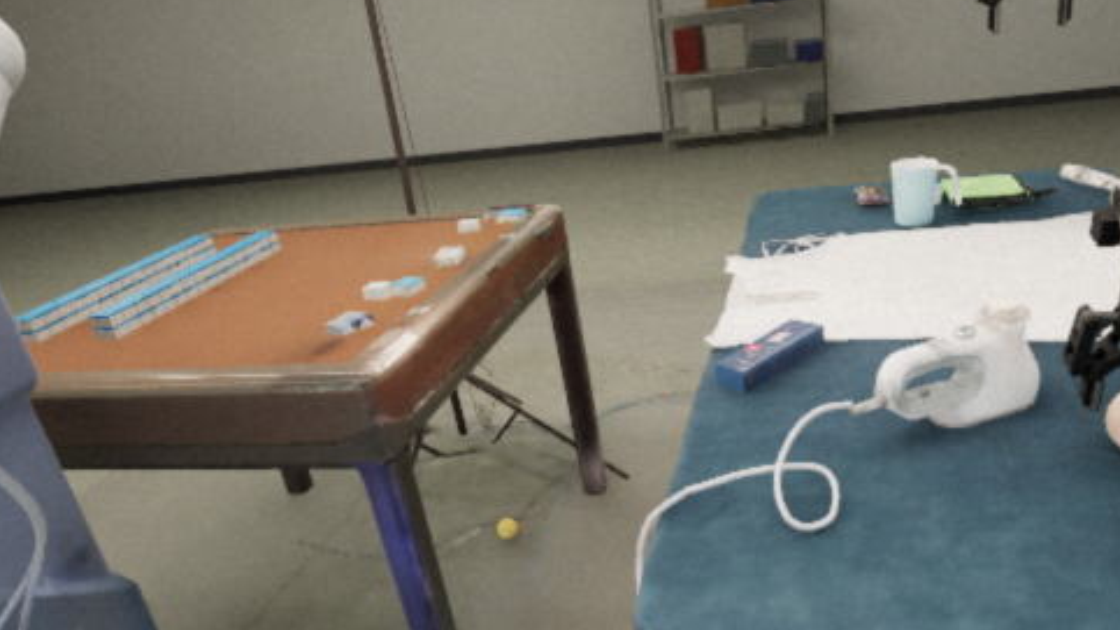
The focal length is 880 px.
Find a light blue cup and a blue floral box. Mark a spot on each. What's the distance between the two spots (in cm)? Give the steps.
Light blue cup: pixel (919, 187), depth ≈ 148.0 cm
Blue floral box: pixel (784, 347), depth ≈ 105.2 cm
Gap in the image plane ≈ 40.5 cm
Depth gap = 148.0 − 105.2 = 42.8 cm
Distance = √(gap in the image plane² + depth gap²) = √(40.5² + 42.8²) = 58.9 cm
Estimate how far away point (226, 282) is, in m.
1.82
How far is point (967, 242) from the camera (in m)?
1.40
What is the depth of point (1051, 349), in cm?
102.7
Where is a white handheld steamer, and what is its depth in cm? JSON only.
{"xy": [984, 394], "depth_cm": 88.7}
